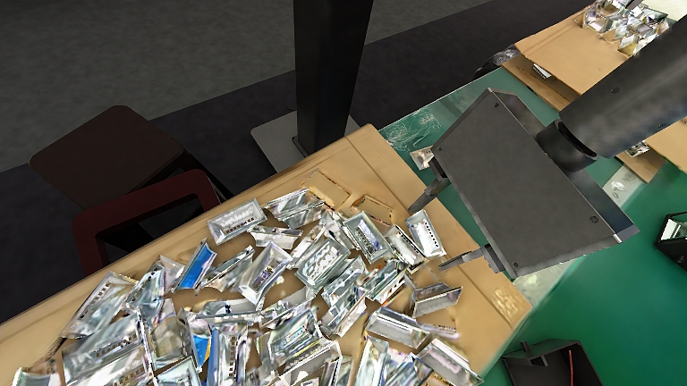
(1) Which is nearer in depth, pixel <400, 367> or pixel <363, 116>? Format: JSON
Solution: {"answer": "pixel <400, 367>"}
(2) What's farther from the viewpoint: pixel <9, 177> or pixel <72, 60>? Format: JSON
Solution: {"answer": "pixel <72, 60>"}
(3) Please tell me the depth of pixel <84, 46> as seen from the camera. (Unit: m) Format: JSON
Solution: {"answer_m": 1.39}
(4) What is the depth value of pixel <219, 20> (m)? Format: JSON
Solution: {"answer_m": 1.63}
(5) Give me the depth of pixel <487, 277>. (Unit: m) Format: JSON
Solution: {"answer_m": 0.35}
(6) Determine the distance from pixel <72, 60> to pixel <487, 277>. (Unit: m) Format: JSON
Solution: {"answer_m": 2.01}
